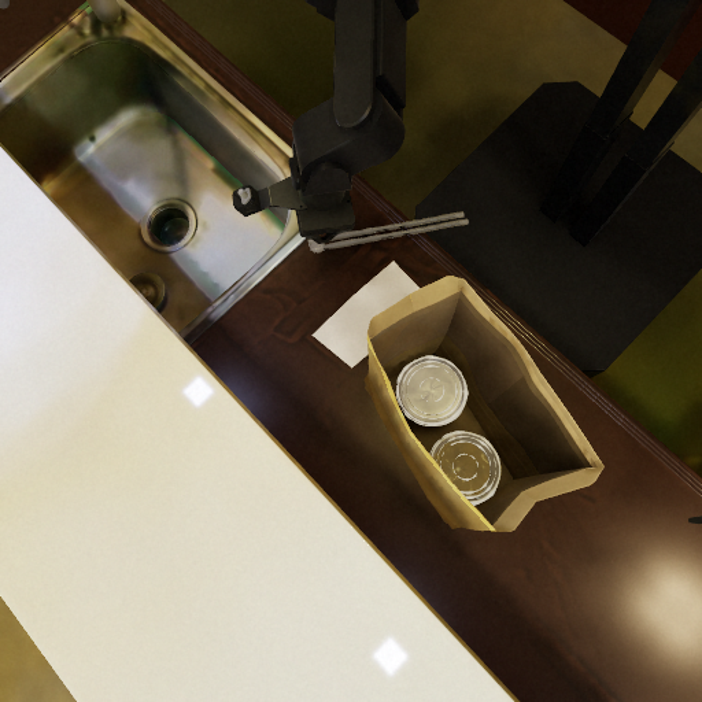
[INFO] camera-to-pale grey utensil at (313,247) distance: 84.0 centimetres
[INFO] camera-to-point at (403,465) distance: 76.9 centimetres
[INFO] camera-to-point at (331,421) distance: 79.1 centimetres
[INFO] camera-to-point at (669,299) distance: 131.7 centimetres
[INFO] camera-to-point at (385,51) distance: 55.1 centimetres
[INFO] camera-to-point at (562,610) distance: 71.3 centimetres
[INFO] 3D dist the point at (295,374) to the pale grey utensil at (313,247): 19.4 centimetres
